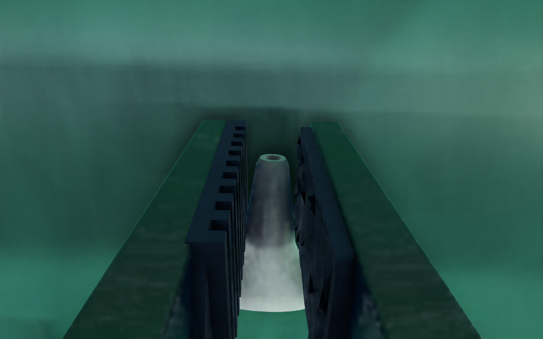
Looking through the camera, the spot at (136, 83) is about 7.9cm away.
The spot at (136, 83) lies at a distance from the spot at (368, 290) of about 7.0cm.
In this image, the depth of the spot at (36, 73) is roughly 7.9cm.
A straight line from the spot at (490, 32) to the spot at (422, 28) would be 1.5cm long.
